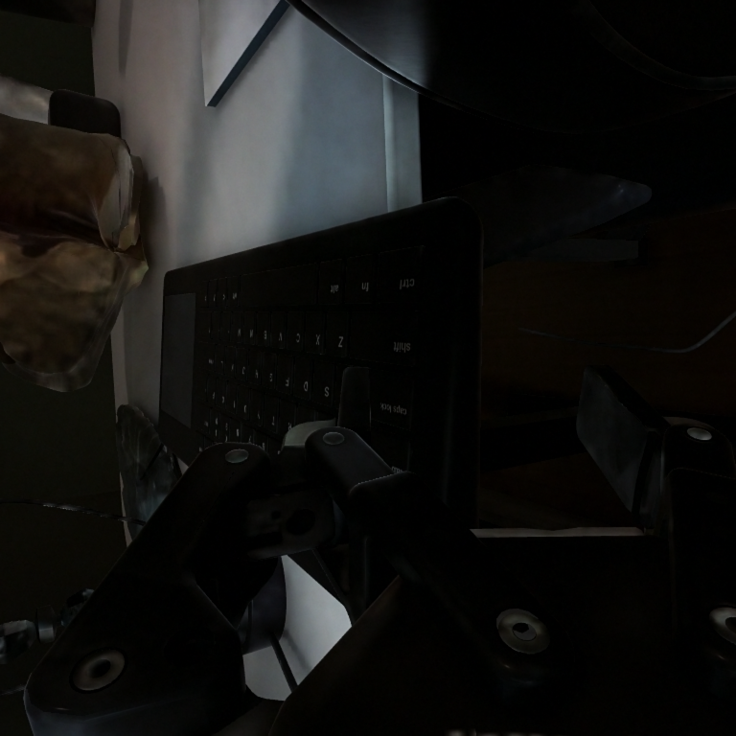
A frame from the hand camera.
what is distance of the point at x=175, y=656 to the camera 7.4 cm or so.
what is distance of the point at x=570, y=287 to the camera 105.3 cm or so.
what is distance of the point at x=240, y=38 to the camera 31.4 cm or so.
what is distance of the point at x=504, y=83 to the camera 20.1 cm or so.
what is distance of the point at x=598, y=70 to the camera 19.7 cm or so.
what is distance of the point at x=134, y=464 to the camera 62.2 cm or so.
